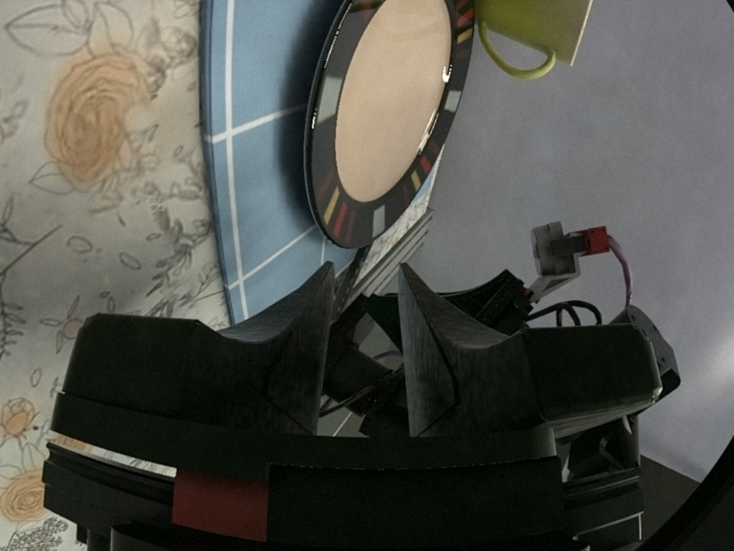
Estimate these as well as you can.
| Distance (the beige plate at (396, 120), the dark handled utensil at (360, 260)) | 4.9 in. |
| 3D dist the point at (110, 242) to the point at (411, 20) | 8.0 in. |
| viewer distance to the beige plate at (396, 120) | 9.4 in. |
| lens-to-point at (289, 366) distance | 3.1 in. |
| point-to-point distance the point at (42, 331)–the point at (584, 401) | 5.8 in. |
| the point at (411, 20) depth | 7.2 in. |
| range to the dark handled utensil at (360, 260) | 12.2 in. |
